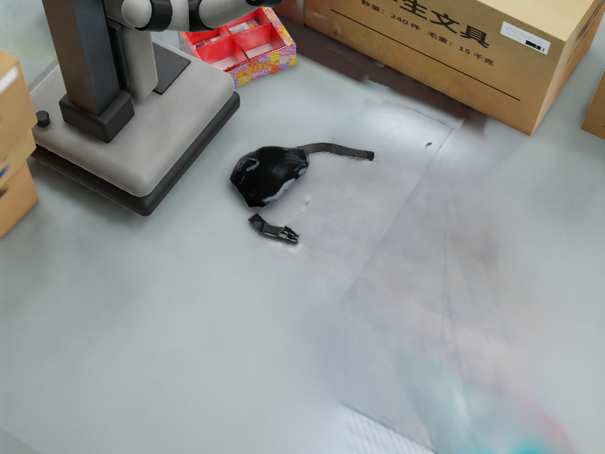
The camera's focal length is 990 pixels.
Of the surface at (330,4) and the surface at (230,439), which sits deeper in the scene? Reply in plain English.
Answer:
The more distant is the surface at (330,4).
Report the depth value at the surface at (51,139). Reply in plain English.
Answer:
Its depth is about 271 cm.
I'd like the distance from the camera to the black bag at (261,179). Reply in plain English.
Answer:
280 cm.
